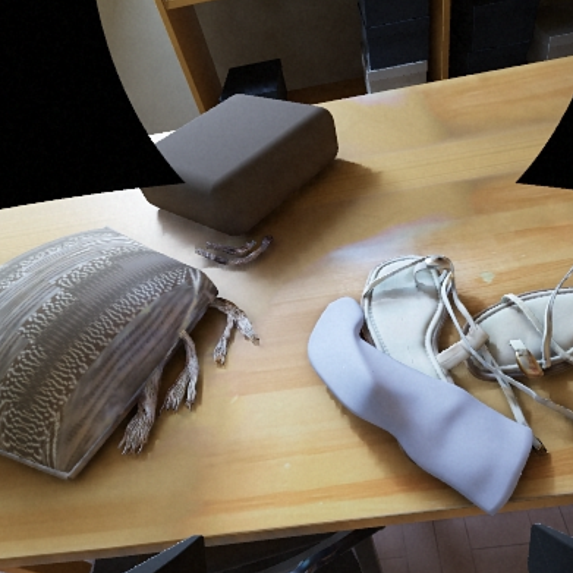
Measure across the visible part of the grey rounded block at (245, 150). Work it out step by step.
Actual size ≈ 25.3 cm
Edge pixels: (170, 212), (302, 104)
Size in the image = √((302 − 170)² + (212 − 104)²) = 171 px
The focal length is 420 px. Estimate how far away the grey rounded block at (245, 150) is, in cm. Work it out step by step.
Depth = focal length × actual size ÷ size in the image = 420 × 25.3 ÷ 171 = 62.1 cm
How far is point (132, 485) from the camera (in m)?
0.376
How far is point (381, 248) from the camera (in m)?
0.529
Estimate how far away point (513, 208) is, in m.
0.540
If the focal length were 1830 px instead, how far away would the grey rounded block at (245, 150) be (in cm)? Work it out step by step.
Depth = focal length × actual size ÷ size in the image = 1830 × 25.3 ÷ 171 = 270.8 cm
